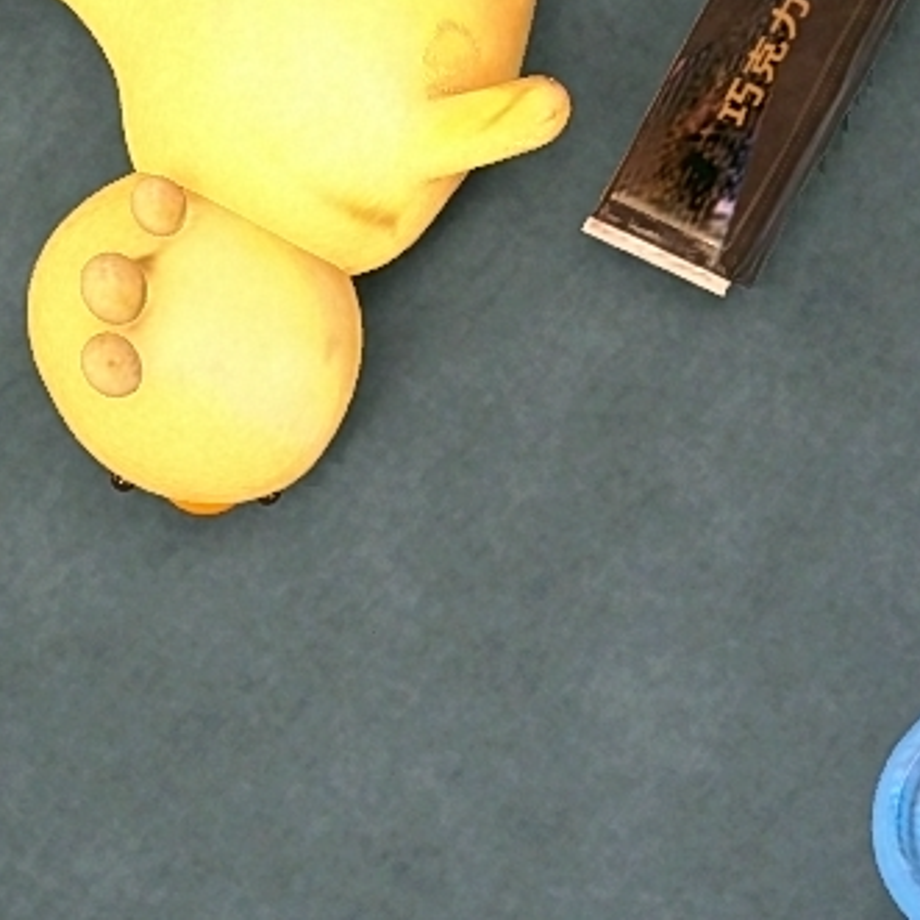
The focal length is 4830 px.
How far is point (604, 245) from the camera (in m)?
1.410
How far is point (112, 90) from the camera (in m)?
1.437
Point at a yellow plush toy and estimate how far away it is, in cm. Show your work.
Position in the image: (232, 332)
Opposite edges: (72, 213), (548, 77)
Span in pixels = sqrt((548 - 72)^2 + (213 - 77)^2) = 495 px
Physical span ≈ 13.8 cm
Distance from the camera = focal length * physical span / span in pixels = 4830 * 13.8 / 495 = 134.7 cm
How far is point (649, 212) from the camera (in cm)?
137.3
